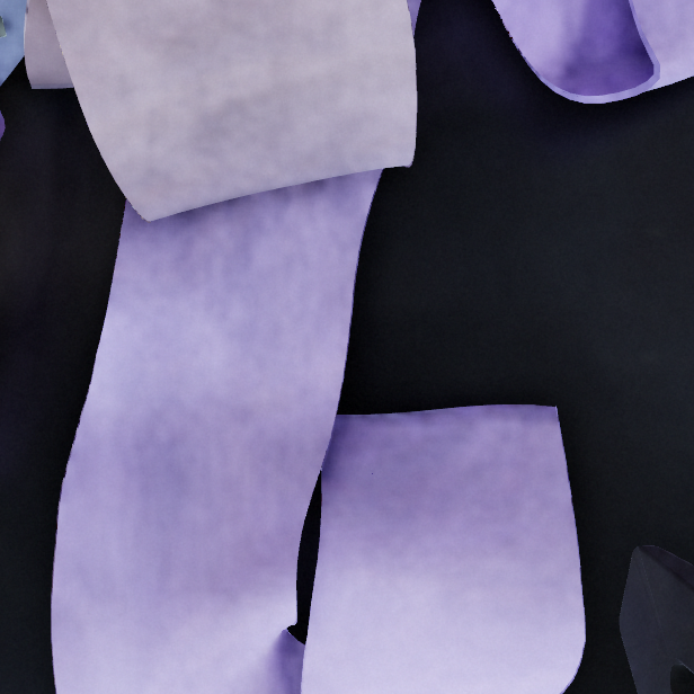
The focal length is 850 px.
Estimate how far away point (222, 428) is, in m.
0.14
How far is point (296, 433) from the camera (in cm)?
14.0
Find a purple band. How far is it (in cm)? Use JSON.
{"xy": [213, 410], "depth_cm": 13.9}
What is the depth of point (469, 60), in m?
0.16
